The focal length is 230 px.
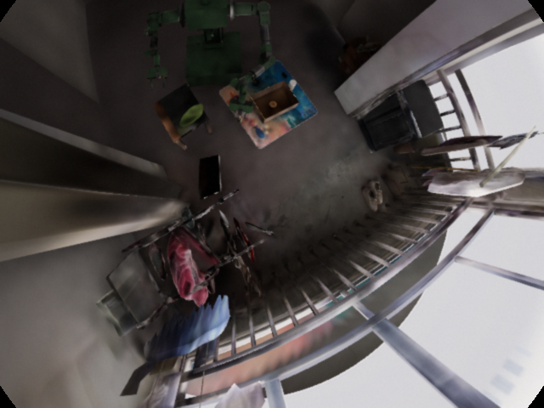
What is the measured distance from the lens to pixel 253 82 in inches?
61.76

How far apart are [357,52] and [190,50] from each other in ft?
5.147

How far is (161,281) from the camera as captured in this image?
1.516 m

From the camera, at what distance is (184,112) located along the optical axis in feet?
5.139

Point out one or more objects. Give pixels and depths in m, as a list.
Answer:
- brown cardboard box (288, 102): 1.632 m
- dark carton (211, 187): 1.876 m

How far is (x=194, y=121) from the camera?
1.584 m

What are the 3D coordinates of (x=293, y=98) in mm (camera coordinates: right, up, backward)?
(163, 796, -1563)

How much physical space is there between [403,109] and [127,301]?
7.834ft

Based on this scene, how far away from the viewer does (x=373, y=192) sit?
86.69 inches

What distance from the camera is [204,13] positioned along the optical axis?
1008mm

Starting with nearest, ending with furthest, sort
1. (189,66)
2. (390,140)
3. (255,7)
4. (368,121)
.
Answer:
(255,7)
(189,66)
(390,140)
(368,121)

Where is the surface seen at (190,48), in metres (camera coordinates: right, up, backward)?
(-0.757, 1.447, -1.662)

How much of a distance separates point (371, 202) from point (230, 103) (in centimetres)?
171.4

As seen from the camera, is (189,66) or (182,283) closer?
(182,283)

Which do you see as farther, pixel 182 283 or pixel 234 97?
pixel 234 97

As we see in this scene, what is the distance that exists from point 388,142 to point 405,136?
10.04 inches

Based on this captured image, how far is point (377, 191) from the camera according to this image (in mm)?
2207

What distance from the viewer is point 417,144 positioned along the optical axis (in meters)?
1.510
